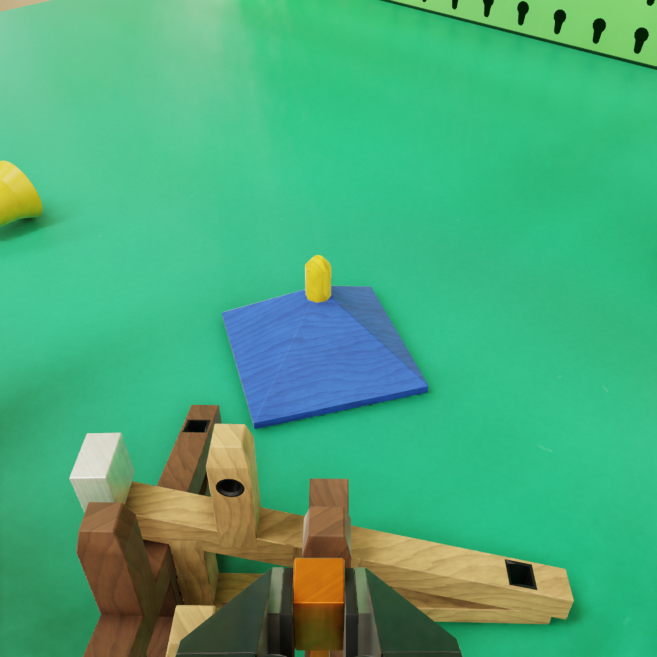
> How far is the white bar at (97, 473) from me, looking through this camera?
22.8 centimetres
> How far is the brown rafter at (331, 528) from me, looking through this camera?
19.9 centimetres
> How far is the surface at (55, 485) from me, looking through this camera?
33.6 centimetres
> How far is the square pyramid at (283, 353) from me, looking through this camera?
37.1 centimetres
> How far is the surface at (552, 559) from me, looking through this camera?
30.5 centimetres
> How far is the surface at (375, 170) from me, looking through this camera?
58.9 centimetres
